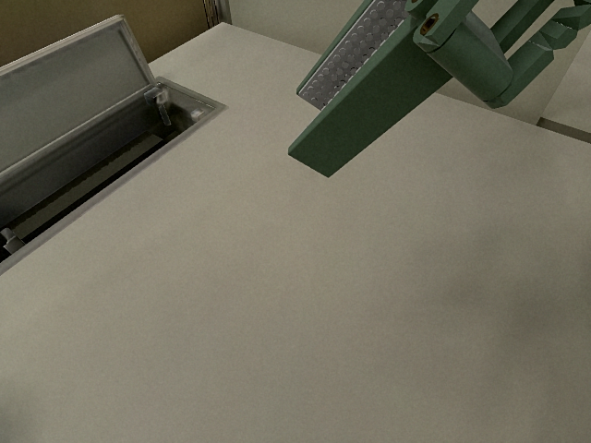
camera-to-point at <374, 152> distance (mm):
466
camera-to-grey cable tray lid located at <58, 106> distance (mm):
475
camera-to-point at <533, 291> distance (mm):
343
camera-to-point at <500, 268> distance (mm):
359
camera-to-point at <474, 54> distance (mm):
99
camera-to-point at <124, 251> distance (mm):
381
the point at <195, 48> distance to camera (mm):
641
